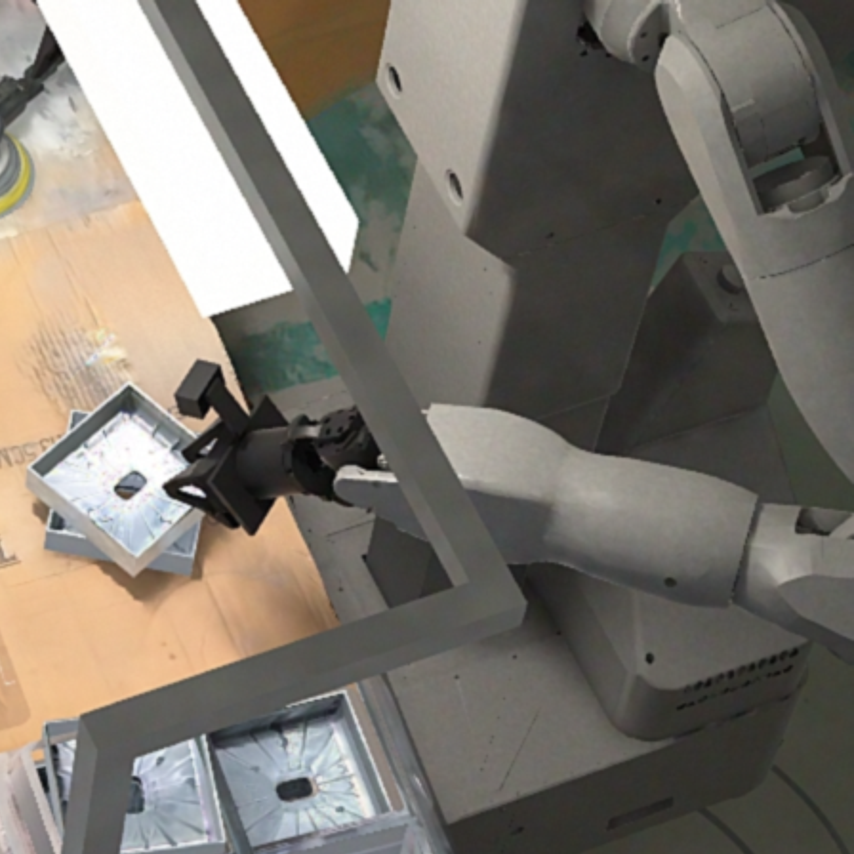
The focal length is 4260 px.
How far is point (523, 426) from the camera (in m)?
3.439
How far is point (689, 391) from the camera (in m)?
4.090
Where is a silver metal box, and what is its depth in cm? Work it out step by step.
Pixel: (100, 458)
Endpoints: (76, 426), (183, 533)
Apparent size = sqrt((183 - 76)**2 + (533 - 426)**2) = 151 px
Real size ~ 13.7 cm
Depth = focal length * real size / apparent size = 4260 * 13.7 / 151 = 386.5 cm
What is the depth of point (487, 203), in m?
3.544
